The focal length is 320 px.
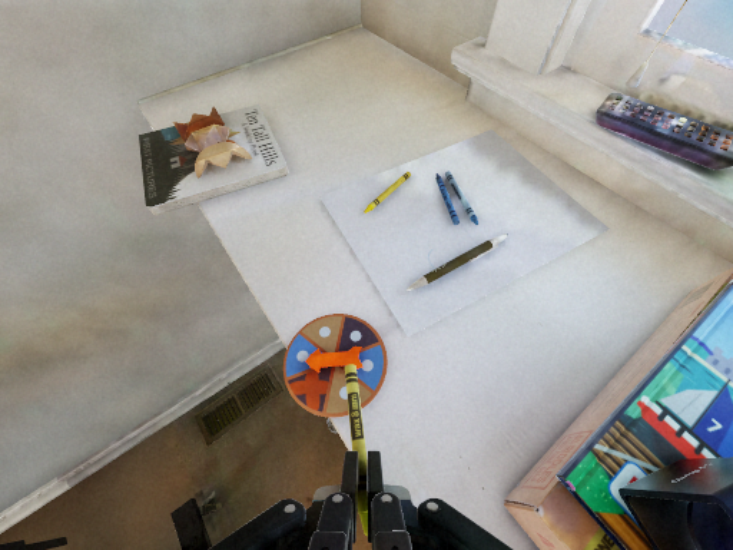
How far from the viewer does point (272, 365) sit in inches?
54.66

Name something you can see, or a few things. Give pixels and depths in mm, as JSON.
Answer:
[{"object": "white paper sheet", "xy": [418, 248], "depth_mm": 366}, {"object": "pen", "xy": [491, 242], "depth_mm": 356}, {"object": "cardboard game box", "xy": [534, 513], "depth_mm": 200}, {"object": "book", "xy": [165, 148], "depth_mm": 450}, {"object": "black remote", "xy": [695, 149], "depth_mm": 315}]

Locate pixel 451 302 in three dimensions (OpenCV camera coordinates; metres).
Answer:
(0.088, 0.029, 0.330)

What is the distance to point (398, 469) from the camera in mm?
256

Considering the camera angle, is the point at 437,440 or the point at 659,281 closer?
the point at 437,440

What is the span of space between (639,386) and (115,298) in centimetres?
97.6

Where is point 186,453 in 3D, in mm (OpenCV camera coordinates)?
(-689, 683, 1220)

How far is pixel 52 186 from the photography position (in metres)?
0.55

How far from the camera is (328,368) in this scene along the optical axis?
0.29 m

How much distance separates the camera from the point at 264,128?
46.9 cm

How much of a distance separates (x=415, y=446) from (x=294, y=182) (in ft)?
1.13

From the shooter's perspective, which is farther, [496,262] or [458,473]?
[496,262]

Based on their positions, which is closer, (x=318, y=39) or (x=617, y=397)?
(x=617, y=397)

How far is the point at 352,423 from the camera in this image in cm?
19.3

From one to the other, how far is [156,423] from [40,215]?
1.01 metres

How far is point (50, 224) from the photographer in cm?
58.3

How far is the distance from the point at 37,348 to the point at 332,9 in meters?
0.99

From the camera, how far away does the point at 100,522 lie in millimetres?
1115
